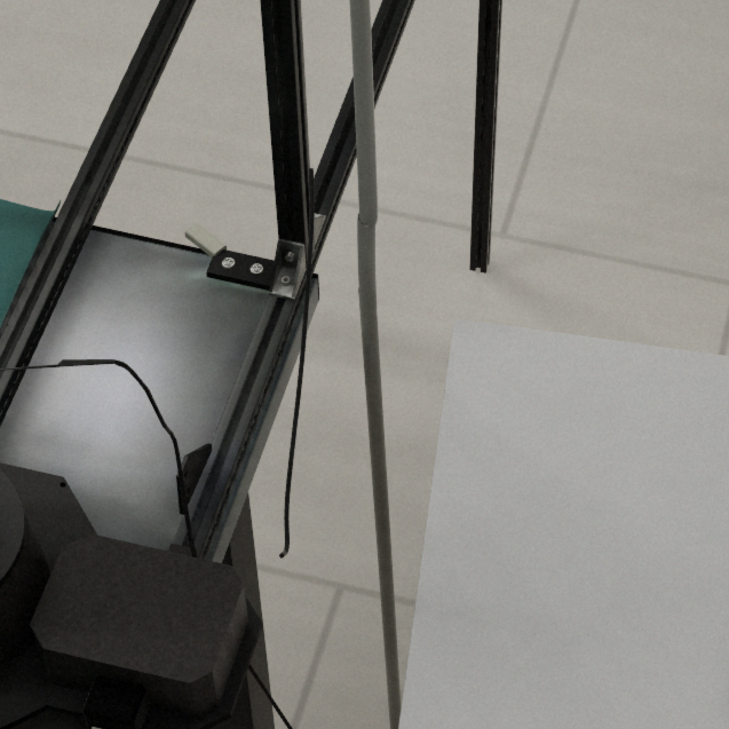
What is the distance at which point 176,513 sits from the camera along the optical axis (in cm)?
142.5

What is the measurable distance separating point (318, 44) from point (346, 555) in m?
0.743

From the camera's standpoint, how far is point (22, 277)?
151.1cm

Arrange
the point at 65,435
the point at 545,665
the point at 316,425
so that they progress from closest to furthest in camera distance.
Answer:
the point at 545,665
the point at 65,435
the point at 316,425

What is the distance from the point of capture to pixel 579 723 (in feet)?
4.412

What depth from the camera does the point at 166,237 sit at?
2516 mm

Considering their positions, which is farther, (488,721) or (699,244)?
(699,244)

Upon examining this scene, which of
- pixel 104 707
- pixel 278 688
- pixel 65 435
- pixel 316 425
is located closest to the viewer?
pixel 104 707

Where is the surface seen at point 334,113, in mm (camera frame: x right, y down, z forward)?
(-36, -304, 2627)

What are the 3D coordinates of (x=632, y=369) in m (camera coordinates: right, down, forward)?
(0.187, 0.003, 1.506)

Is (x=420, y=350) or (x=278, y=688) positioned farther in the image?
(x=420, y=350)

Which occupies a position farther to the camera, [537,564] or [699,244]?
[699,244]

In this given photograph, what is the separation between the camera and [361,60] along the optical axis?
1336 millimetres

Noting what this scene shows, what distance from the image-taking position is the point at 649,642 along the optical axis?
1378 millimetres

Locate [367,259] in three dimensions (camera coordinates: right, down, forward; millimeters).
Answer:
(2, -71, 1453)

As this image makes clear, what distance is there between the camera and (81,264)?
155.0cm

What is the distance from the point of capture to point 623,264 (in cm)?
248.1

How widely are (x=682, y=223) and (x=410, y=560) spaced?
0.557 m

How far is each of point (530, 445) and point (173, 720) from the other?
0.325m

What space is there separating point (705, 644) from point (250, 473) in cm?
32.4

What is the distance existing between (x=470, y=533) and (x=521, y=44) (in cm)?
136.9

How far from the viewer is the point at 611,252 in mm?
2493

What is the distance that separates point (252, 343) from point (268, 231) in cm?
104.9
